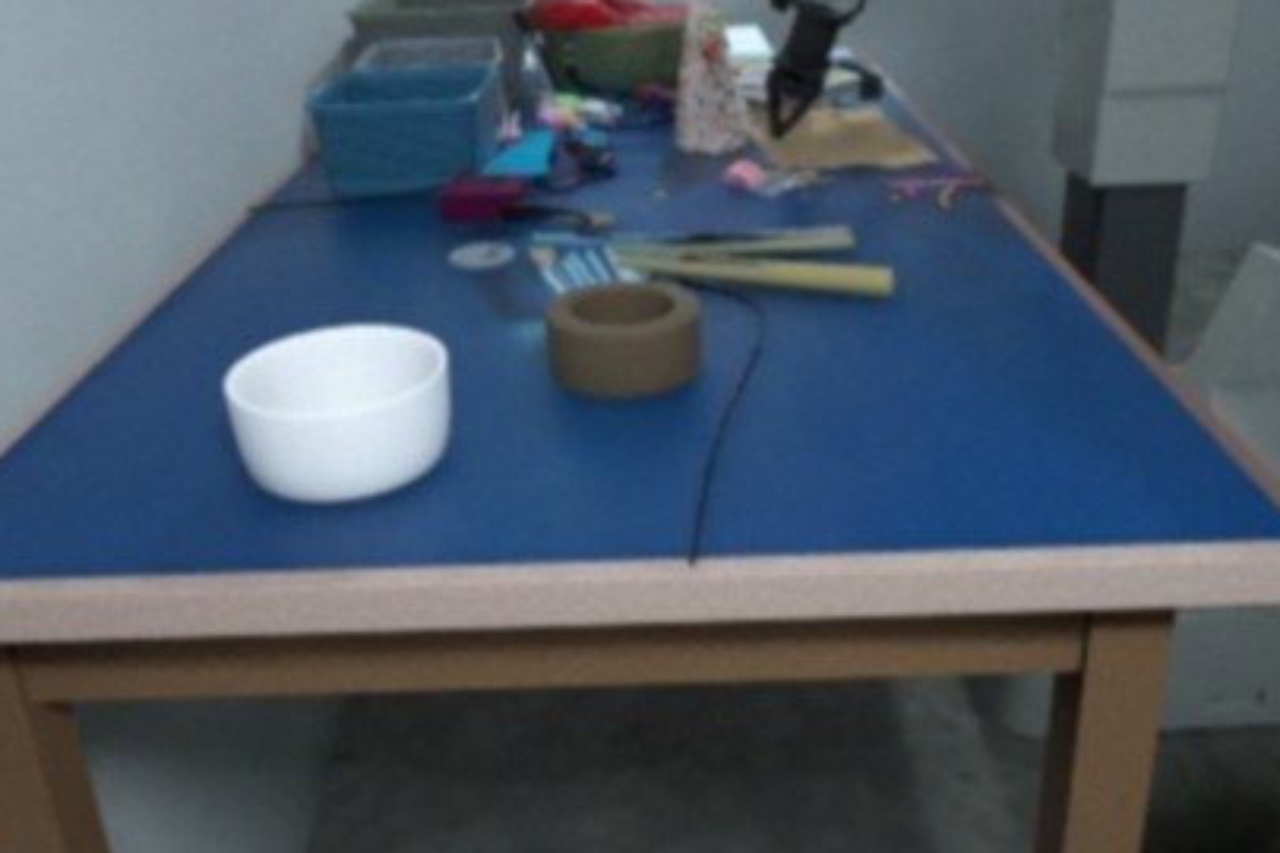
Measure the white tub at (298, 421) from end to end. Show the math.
True size ~ 13.4 cm
Opposite edges: (234, 435), (448, 392)
Size in pixels = sqrt((448 - 234)**2 + (435 - 392)**2) = 218 px
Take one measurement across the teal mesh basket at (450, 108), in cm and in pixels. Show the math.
True size ~ 21.2 cm
Opposite edges: (316, 135), (492, 128)
Size in pixels = sqrt((492 - 316)**2 + (135 - 128)**2) = 176 px
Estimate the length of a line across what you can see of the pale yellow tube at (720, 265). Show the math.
True size ~ 25.1 cm
Opposite edges: (616, 255), (893, 283)
Size in pixels = sqrt((893 - 616)**2 + (283 - 255)**2) = 278 px
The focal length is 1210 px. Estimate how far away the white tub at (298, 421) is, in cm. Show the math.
Depth = focal length * true size / size in pixels = 1210 * 13.4 / 218 = 74.4 cm
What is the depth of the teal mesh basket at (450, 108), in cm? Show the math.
Depth = focal length * true size / size in pixels = 1210 * 21.2 / 176 = 145.8 cm
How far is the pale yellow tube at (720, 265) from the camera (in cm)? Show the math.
Depth = focal length * true size / size in pixels = 1210 * 25.1 / 278 = 109.2 cm
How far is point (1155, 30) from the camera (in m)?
1.456
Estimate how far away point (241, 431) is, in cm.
74.6
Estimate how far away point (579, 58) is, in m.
1.845
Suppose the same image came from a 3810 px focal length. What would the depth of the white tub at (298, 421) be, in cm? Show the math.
Depth = focal length * true size / size in pixels = 3810 * 13.4 / 218 = 234.2 cm
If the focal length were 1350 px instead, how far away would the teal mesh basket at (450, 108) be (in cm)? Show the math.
Depth = focal length * true size / size in pixels = 1350 * 21.2 / 176 = 162.6 cm
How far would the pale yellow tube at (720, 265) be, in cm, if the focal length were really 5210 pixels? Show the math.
Depth = focal length * true size / size in pixels = 5210 * 25.1 / 278 = 470.4 cm
